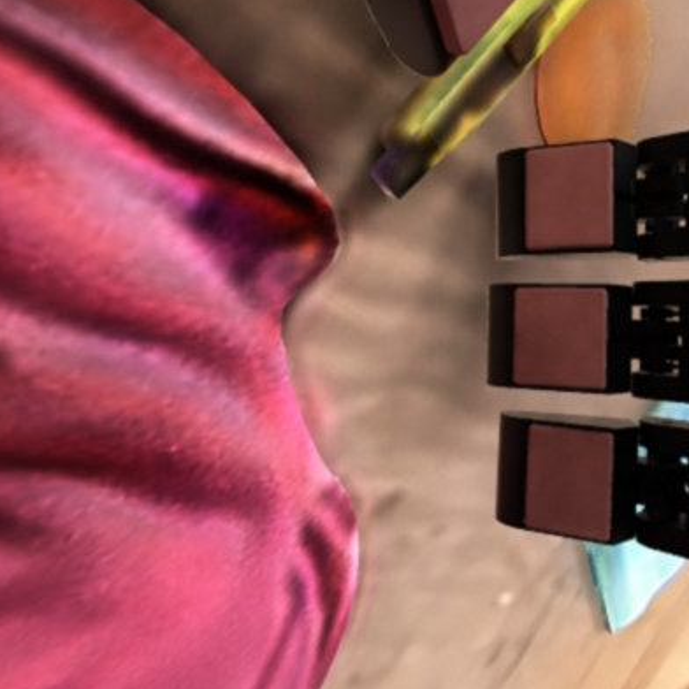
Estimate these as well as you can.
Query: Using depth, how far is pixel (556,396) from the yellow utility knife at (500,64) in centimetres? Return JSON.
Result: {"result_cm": 12.5}
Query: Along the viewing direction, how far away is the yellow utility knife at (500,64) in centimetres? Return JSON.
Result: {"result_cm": 12.1}
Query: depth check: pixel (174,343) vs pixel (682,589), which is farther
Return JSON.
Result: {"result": "pixel (682,589)"}
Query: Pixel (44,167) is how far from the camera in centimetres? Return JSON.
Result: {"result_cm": 7.8}
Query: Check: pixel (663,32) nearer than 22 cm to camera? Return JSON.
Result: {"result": true}
